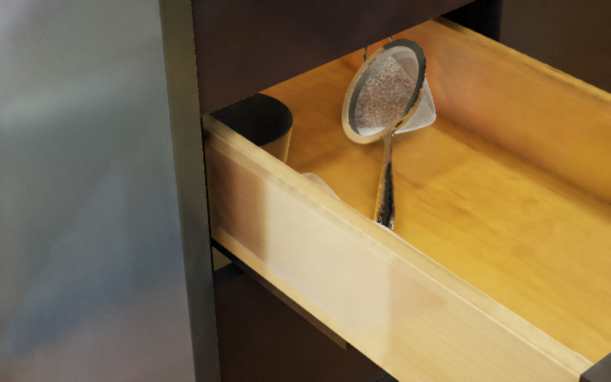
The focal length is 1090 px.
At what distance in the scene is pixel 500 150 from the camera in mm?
938

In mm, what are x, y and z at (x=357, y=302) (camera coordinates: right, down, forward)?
(35, 75, 735)

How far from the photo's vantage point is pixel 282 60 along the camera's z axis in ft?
2.596

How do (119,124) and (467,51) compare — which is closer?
(119,124)

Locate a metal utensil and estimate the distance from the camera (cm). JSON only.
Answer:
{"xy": [409, 97], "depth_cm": 98.2}

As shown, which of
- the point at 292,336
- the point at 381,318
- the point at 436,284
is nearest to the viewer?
the point at 436,284

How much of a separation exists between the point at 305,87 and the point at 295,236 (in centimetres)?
29.6

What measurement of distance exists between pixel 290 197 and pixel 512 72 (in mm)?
255

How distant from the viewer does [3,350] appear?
4.334 ft

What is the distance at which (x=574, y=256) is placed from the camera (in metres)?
0.817

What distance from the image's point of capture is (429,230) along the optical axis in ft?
2.771

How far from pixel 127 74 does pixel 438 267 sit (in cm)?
26.5

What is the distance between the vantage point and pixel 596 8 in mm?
1034

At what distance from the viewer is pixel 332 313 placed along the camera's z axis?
2.511 ft

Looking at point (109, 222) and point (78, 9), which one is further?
point (109, 222)

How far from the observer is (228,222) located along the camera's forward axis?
2.735 feet

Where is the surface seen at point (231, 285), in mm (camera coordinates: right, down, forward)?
(-59, 75, 866)

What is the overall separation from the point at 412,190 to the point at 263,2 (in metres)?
0.222
